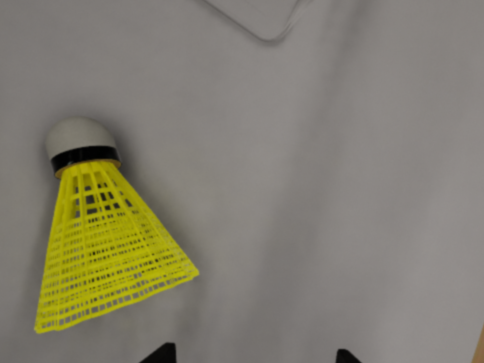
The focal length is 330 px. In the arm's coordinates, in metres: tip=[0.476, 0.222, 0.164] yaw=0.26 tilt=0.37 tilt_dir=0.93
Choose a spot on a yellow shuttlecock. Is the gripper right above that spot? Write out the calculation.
Yellow shuttlecock: pixel (80, 138)
Spot straight below the gripper: (220, 284)
Offset right in the picture ≈ -0.058 m
Offset up in the picture ≈ 0.069 m
Picture right, in the arm's axes = (cos(yaw), sin(yaw)) = (cos(0.26), sin(0.26)) = (0.966, 0.257)
Picture up, in the arm's axes = (-sin(yaw), cos(yaw)) = (-0.257, 0.966)
Move = offset right × picture right + offset up × picture up = -0.058 × (0.966, 0.257) + 0.069 × (-0.257, 0.966) = (-0.074, 0.052) m
New position = tip + move = (0.476, 0.222) + (-0.074, 0.052) = (0.402, 0.274) m
Distance to move = √((-0.074)² + 0.052²) = 0.090 m
Lined up (within 0.02 m)? 0.090 ≥ 0.02, so no
